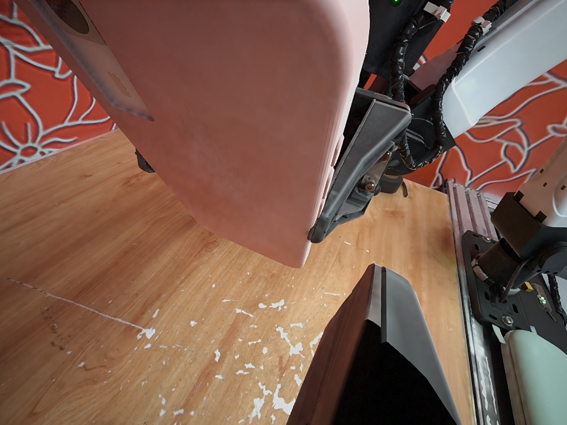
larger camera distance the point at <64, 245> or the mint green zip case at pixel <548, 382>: the point at <64, 245>
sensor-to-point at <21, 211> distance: 35.8 cm
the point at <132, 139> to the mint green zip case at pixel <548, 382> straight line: 43.1 cm
